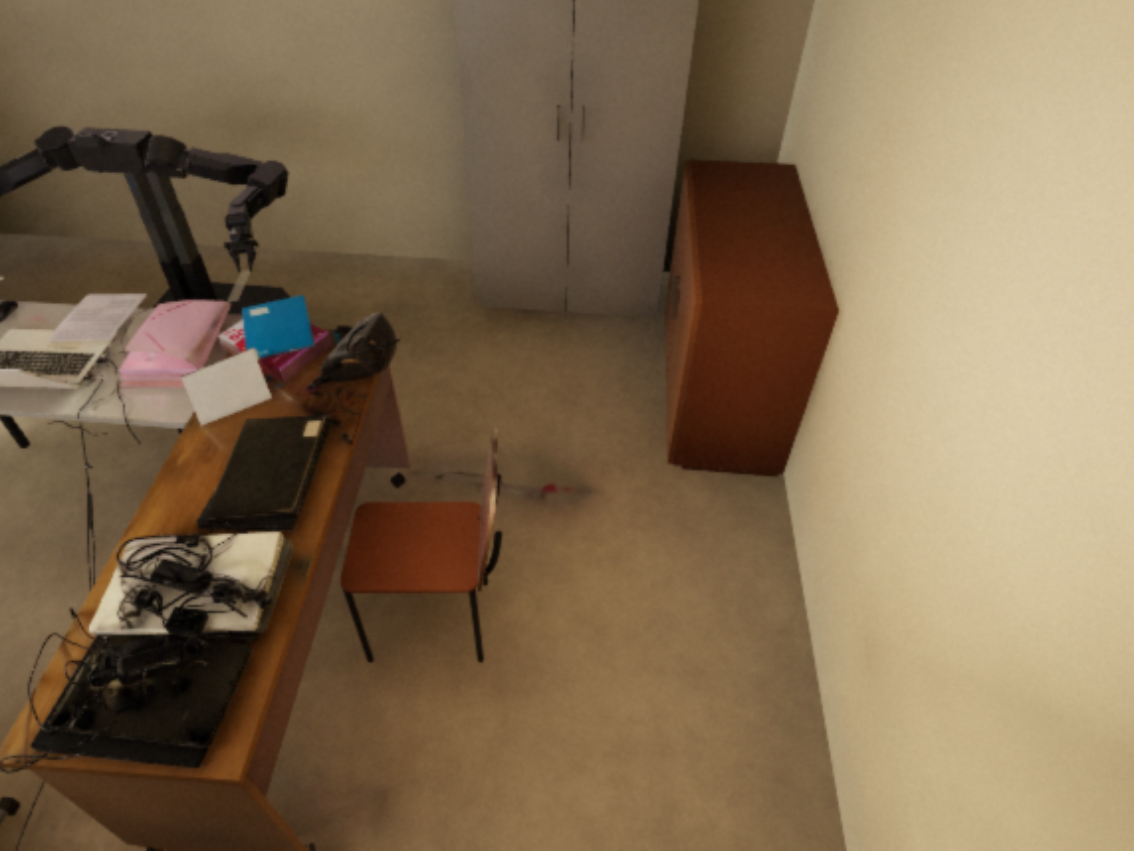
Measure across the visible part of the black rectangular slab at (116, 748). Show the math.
True size ≈ 35.5 cm
Edges: (33, 739), (203, 758)
Apparent size = √((203 - 33)² + (758 - 739)²) = 171 px
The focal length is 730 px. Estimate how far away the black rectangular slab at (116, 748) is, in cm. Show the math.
Depth = focal length · true size / apparent size = 730 · 35.5 / 171 = 151.5 cm
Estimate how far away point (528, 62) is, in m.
2.845
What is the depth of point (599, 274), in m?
3.473
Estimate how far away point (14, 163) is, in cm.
258.2
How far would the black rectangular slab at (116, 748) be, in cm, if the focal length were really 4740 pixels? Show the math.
Depth = focal length · true size / apparent size = 4740 · 35.5 / 171 = 984.0 cm
